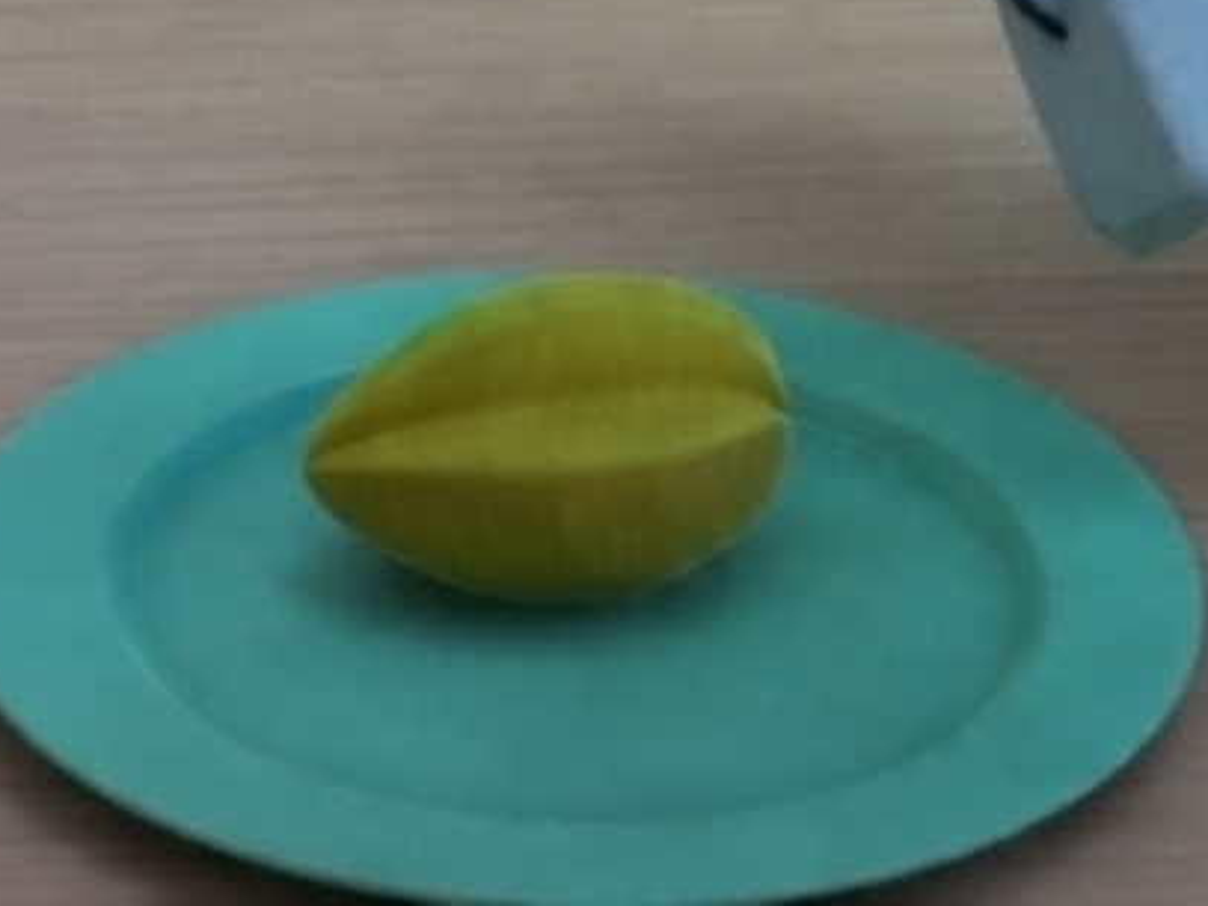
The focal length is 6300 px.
Operator: Tell me how long the yellow green starfruit at pixel (580, 384) is, end to end. I need it in m. Roughly is fine.
Robot: 0.1 metres.
Operator: How far into the scene is the yellow green starfruit at pixel (580, 384), counting from the camera, in m? Roughly is fine.
Robot: 1.2 metres.
